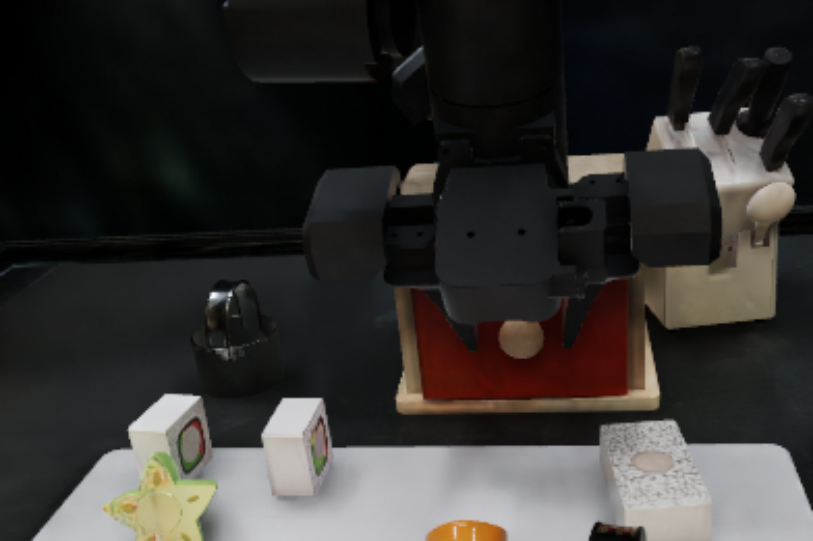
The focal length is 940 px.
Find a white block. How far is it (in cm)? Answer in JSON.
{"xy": [650, 475], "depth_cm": 41.3}
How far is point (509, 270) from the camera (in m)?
0.360
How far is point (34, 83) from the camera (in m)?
0.811
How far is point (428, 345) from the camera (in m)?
0.519
